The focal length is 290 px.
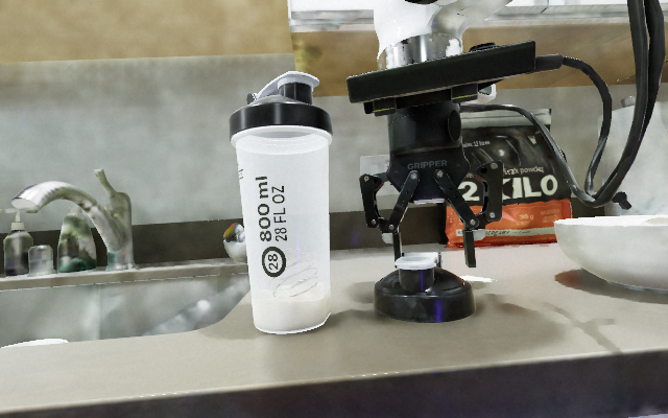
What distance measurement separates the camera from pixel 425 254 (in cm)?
30.7

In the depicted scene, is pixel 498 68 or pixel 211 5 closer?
pixel 498 68

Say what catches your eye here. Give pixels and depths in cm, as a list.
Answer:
- clear blender bottle [301,208]: 23.9 cm
- black shaker lid [416,276]: 25.4 cm
- dish soap [81,251]: 69.3 cm

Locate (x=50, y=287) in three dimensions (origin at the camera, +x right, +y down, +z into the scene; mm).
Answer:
(-604, 168, 620)

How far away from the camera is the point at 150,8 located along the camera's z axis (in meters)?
0.621

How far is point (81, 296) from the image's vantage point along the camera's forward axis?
62.3cm

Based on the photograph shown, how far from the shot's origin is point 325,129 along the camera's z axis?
251mm

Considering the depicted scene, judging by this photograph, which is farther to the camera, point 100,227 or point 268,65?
point 268,65

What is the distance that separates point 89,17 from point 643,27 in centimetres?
90.5

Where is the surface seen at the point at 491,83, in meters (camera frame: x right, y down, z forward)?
(0.130, -0.104, 0.241)

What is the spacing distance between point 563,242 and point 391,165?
21.6 centimetres

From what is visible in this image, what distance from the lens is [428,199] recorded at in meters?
0.299

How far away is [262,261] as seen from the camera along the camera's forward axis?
0.240 metres

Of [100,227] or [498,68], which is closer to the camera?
[498,68]

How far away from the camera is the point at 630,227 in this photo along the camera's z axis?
0.859ft

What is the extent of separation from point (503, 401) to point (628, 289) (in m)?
0.235

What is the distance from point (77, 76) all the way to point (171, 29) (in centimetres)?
33.0

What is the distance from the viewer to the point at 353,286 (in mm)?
380
